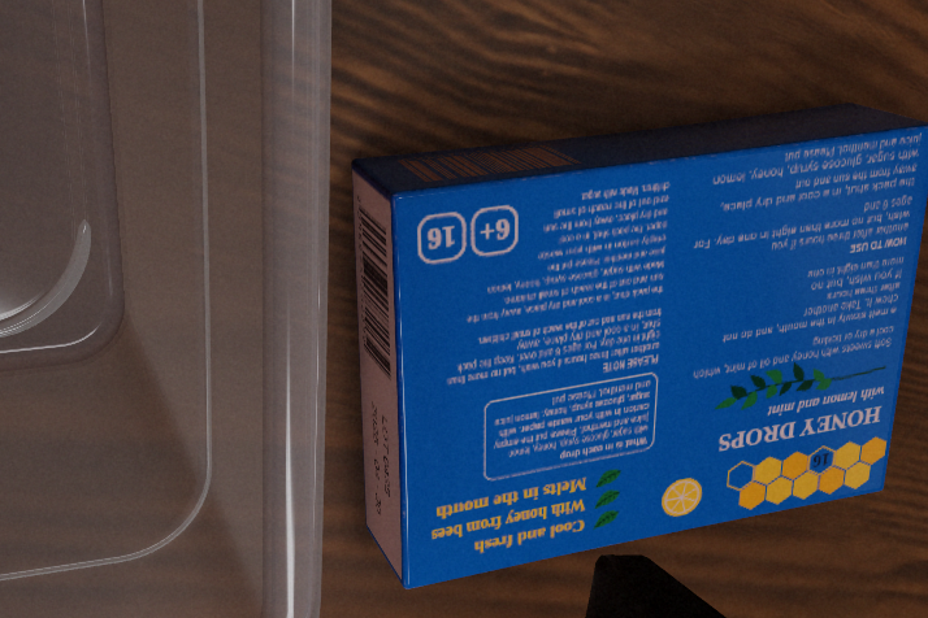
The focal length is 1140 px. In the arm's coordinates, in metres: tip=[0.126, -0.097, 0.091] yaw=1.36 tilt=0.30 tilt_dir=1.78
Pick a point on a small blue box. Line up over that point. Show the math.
Small blue box: pixel (545, 296)
Spot straight below the gripper: (178, 354)
Offset right in the picture ≈ 0.072 m
Offset up in the picture ≈ -0.008 m, ignoring height (the point only appears above the landing spot because of the viewpoint)
Picture right, in the arm's axes = (cos(yaw), sin(yaw)) = (cos(1.36), sin(1.36)) = (0.209, 0.978)
Picture up, in the arm's axes = (-sin(yaw), cos(yaw)) = (-0.978, 0.209)
Move = offset right * picture right + offset up * picture up = 0.072 * (0.209, 0.978) + (-0.008) * (-0.978, 0.209) = (0.023, 0.069) m
New position = tip + move = (0.126, -0.097) + (0.023, 0.069) = (0.149, -0.028) m
Length of the move = sqrt(0.023^2 + 0.069^2) = 0.073 m
Already lined up (within 0.02 m)? 0.073 >= 0.02, so no
